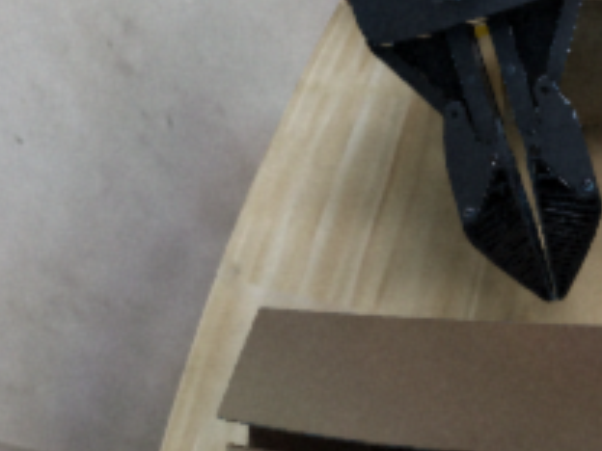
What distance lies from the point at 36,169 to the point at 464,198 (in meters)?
0.351

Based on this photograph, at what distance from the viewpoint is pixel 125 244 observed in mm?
501

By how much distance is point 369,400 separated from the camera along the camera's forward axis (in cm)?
15.4

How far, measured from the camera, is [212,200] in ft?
2.022

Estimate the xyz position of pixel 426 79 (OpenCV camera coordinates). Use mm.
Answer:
(48, -59, 200)

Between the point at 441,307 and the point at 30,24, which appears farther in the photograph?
the point at 30,24

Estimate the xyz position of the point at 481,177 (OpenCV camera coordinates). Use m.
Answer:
(0.071, -0.019, 0.198)

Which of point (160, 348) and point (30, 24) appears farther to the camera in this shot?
point (160, 348)

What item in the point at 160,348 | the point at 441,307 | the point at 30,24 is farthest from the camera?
the point at 160,348

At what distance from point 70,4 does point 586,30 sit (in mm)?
402

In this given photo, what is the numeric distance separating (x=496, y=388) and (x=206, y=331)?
26.0 centimetres

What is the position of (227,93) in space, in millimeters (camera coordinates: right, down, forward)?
(-92, -156, 618)

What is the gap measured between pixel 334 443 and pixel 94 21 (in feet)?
1.371

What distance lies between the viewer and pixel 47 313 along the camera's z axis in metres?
0.420

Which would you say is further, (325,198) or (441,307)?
(325,198)

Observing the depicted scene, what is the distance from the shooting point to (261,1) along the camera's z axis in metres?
0.651

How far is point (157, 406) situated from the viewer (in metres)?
0.544

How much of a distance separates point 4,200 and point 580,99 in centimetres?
43.1

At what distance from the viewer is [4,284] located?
15.00 inches

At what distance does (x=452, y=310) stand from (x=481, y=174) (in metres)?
0.131

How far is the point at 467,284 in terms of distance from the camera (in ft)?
1.015

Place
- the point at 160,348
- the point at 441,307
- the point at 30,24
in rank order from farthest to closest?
1. the point at 160,348
2. the point at 30,24
3. the point at 441,307

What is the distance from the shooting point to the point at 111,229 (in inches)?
19.02
